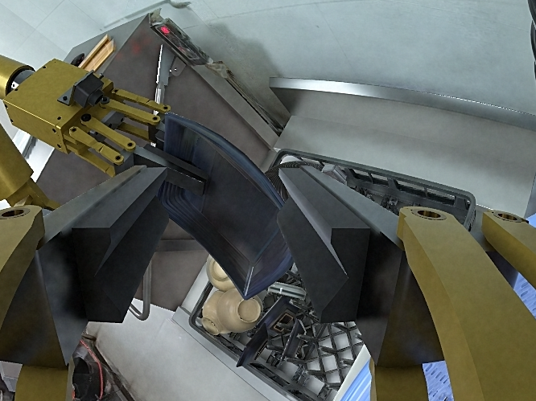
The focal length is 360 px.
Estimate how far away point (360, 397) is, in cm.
16.7
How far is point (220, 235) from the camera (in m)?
0.367
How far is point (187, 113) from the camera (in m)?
0.831
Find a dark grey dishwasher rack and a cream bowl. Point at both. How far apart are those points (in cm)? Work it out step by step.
Dark grey dishwasher rack: at (287, 382), depth: about 69.6 cm
Cream bowl: at (228, 315), depth: about 74.0 cm
Difference in the image plane: about 18.2 cm
Depth difference = 74.0 - 69.6 = 4.4 cm
Distance = sqrt(difference in the image plane^2 + depth difference^2) = sqrt(18.2^2 + 4.4^2) = 18.7 cm
